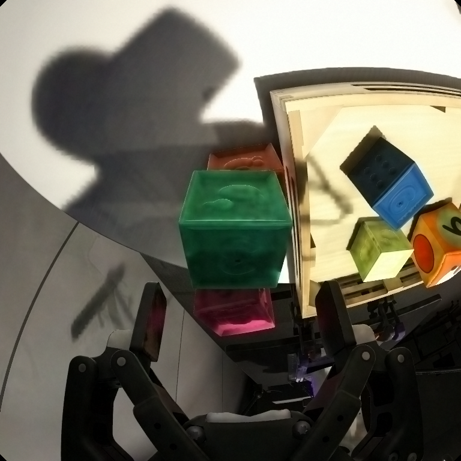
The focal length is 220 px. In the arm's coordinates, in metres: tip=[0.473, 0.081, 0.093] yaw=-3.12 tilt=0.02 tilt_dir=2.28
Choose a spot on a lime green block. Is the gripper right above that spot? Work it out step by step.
Lime green block: at (374, 250)
Where the gripper would land: (241, 266)
Gap right in the image ≈ 0.156 m
Gap up in the image ≈ -0.058 m (as if seen from straight overhead; perspective puts the point's pixel above the landing spot)
Image right, in the arm's axes = (cos(yaw), sin(yaw)) = (cos(-3.12), sin(-3.12)) = (-1.000, -0.022)
Image up, in the arm's axes = (-sin(yaw), cos(yaw)) = (0.022, -1.000)
Move = gap right × image right + gap up × image up = 0.156 × (-1.000, -0.022) + (-0.058) × (0.022, -1.000) = (-0.157, 0.055) m
Target = tip + move = (0.473, 0.081) + (-0.157, 0.055) = (0.316, 0.136) m
Distance to move = √((-0.157)² + 0.055²) = 0.166 m
Lined up (within 0.02 m)? 0.166 ≥ 0.02, so no
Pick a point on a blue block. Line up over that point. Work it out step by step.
Blue block: at (394, 171)
Where the gripper would land: (241, 266)
Gap right in the image ≈ 0.128 m
Gap up in the image ≈ 0.040 m
Image right, in the arm's axes = (cos(yaw), sin(yaw)) = (cos(-3.12), sin(-3.12)) = (-1.000, -0.022)
Image up, in the arm's axes = (-sin(yaw), cos(yaw)) = (0.022, -1.000)
Move = gap right × image right + gap up × image up = 0.128 × (-1.000, -0.022) + 0.040 × (0.022, -1.000) = (-0.127, -0.043) m
Target = tip + move = (0.473, 0.081) + (-0.127, -0.043) = (0.346, 0.038) m
Distance to move = √((-0.127)² + (-0.043)²) = 0.134 m
Lined up before the move (within 0.02 m)? 0.134 ≥ 0.02, so no
